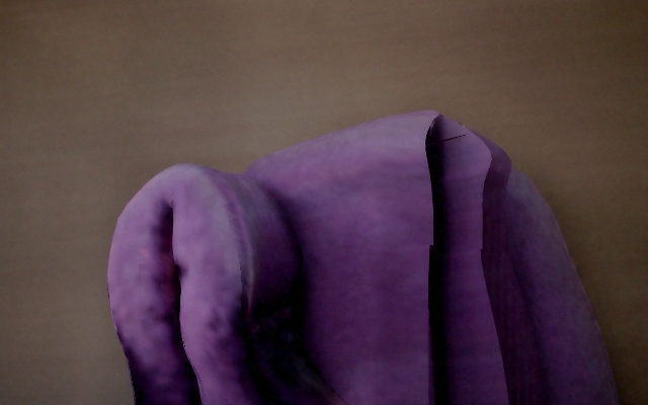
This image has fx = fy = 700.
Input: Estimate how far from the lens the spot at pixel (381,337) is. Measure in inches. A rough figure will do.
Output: 4 inches.
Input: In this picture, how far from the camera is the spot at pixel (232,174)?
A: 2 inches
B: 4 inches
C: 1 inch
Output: B
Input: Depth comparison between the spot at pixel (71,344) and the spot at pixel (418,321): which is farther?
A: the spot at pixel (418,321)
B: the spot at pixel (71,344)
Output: B
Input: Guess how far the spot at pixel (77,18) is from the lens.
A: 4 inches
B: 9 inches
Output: B
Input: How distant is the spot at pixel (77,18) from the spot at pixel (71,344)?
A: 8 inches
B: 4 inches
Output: B
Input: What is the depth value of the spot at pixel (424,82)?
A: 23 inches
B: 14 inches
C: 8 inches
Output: C
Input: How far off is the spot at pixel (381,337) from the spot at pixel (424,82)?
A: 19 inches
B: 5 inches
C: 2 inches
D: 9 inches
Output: B
